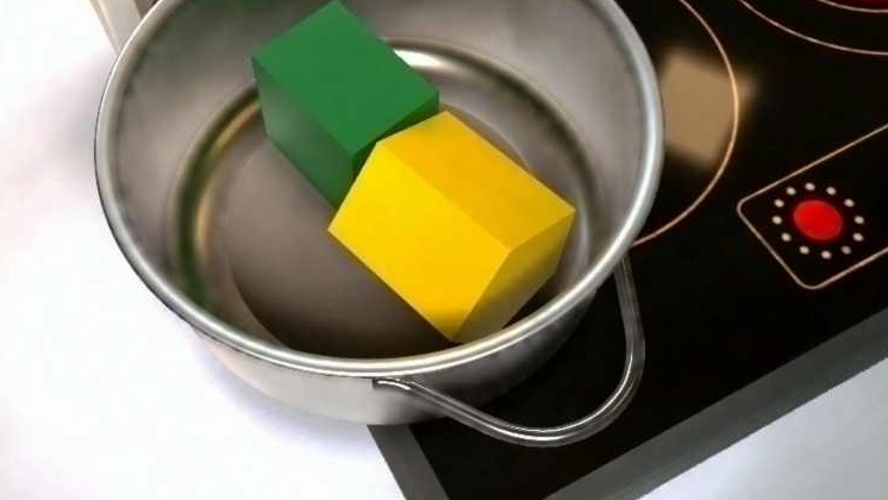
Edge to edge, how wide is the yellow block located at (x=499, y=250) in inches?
2.0 inches
